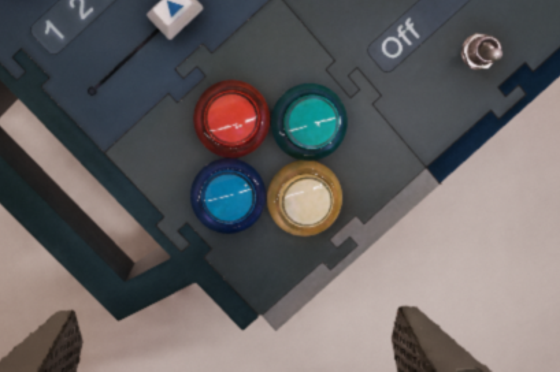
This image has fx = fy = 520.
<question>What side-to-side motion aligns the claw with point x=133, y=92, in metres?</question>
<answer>For point x=133, y=92: 0.05 metres to the left.</answer>
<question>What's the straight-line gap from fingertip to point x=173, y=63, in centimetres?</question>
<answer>Point x=173, y=63 is 13 centimetres away.</answer>
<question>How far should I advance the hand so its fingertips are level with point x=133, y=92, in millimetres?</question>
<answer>Approximately 124 millimetres.</answer>
